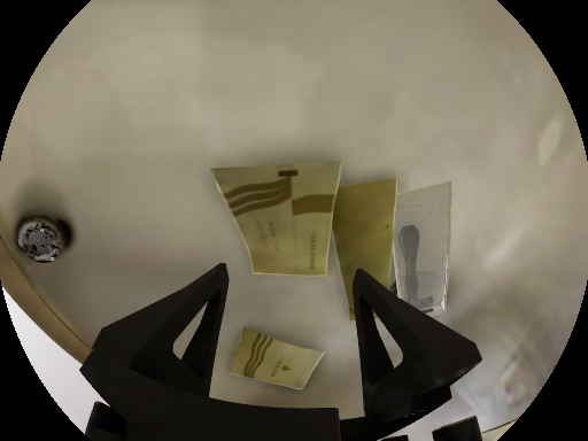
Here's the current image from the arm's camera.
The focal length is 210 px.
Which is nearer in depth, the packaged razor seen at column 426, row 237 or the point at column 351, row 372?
packaged razor seen at column 426, row 237
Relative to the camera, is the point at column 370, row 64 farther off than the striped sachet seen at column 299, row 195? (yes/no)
No
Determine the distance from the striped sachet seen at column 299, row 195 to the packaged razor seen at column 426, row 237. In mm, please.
94
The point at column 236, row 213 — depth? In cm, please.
11.6
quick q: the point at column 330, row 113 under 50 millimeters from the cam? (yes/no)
No
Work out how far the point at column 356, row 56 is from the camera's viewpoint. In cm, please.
6.2
